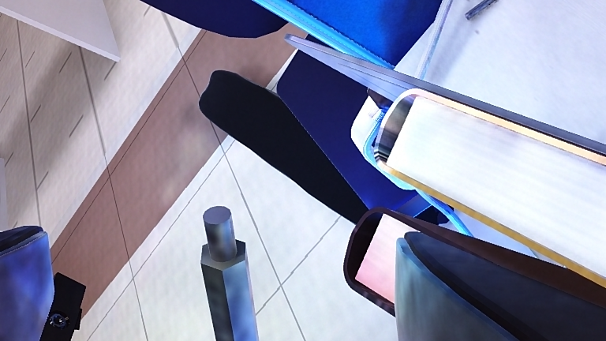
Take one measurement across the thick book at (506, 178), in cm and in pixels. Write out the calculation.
Actual size ~ 2.4 cm
Edge pixels: (483, 223), (533, 130)
Size in the image = sqrt((533 - 483)**2 + (223 - 130)**2) = 106 px
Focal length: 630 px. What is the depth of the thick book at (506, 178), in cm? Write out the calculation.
Distance = focal length * actual size / size in the image = 630 * 2.4 / 106 = 14.3 cm
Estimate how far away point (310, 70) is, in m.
1.084
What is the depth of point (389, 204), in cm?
87.4
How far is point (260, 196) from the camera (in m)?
1.831
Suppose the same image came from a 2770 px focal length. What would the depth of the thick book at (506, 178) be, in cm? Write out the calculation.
Distance = focal length * actual size / size in the image = 2770 * 2.4 / 106 = 62.7 cm
